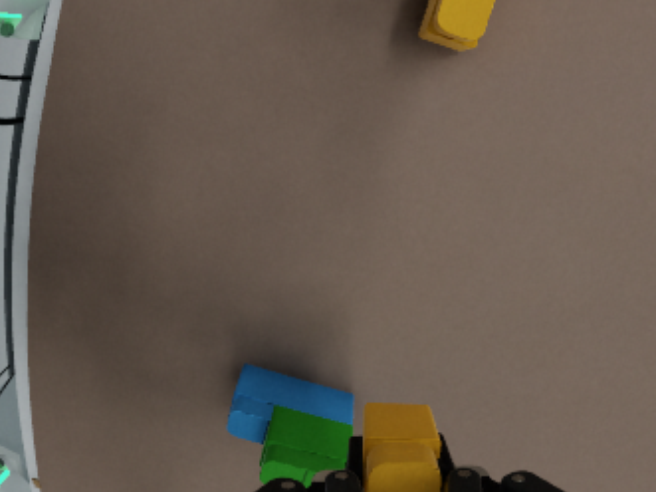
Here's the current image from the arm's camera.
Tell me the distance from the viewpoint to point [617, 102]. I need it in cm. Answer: Roughly 28.3cm
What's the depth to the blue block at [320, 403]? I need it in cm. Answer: Roughly 35.7cm
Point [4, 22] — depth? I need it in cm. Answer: Roughly 37.8cm
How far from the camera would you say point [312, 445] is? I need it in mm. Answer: Roughly 313mm
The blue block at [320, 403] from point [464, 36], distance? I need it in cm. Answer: Roughly 27.5cm
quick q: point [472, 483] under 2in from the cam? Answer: No
